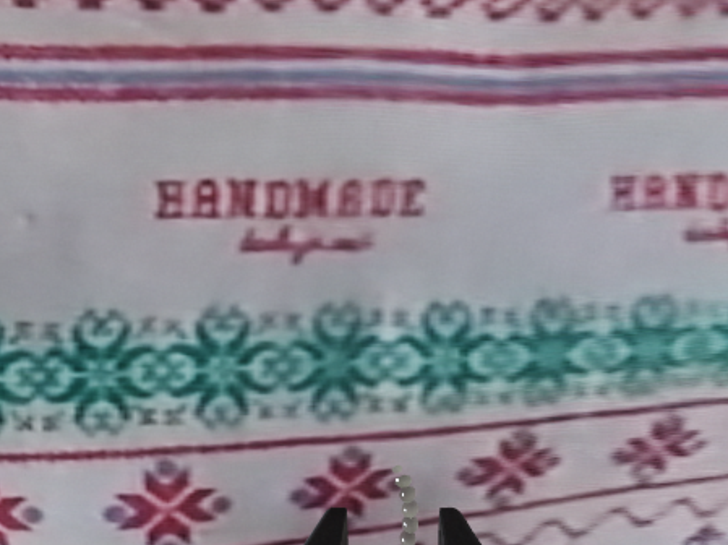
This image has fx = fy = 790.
**Please tell me whether the spot at pixel (404, 505) or the spot at pixel (326, 536) is farther from the camera.**
the spot at pixel (404, 505)

**Camera-to-spot at pixel (464, 537) range? (in cm)**
11.7cm

**The spot at pixel (407, 526) to the spot at pixel (409, 513), how far? (in cm)**
0.3cm

**Depth reading at the spot at pixel (331, 539)? (in cm)**
11.8cm

**how far between the spot at pixel (451, 516) and the spot at pixel (404, 505)
(in cm)**
1.6cm

**How far is the spot at pixel (407, 526) from me, looking through this camera? (in cm)**
14.0cm

